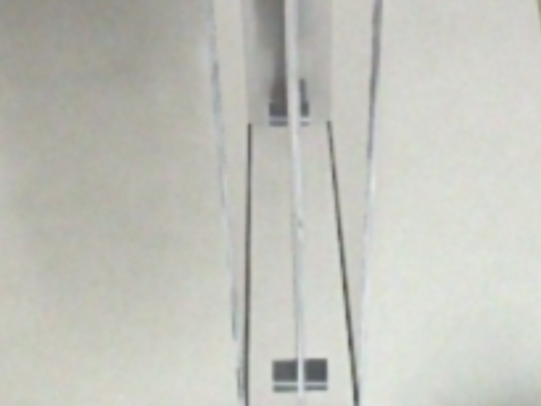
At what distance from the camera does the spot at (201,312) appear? 298 millimeters.
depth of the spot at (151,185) 267 millimeters.
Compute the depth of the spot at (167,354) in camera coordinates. 310 millimeters.
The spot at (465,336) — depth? 306 millimeters.
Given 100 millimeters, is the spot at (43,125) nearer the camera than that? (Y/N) N.
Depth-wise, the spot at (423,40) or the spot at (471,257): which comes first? The spot at (423,40).
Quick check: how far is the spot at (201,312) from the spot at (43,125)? 79 millimeters.
